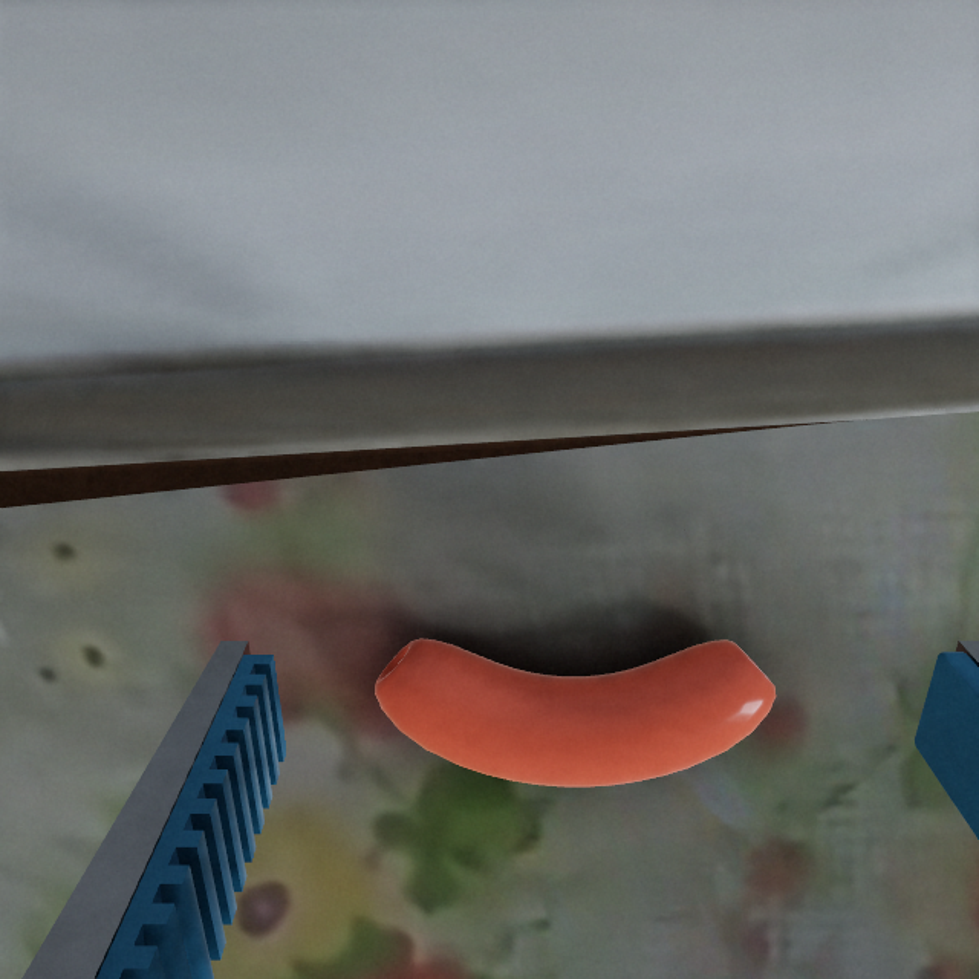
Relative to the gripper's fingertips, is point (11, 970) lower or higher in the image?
lower
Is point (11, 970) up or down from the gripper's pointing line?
down
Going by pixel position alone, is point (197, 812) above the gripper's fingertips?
no
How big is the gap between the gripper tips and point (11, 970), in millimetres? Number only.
140
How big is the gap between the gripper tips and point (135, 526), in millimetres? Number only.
89
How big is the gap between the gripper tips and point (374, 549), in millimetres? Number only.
57
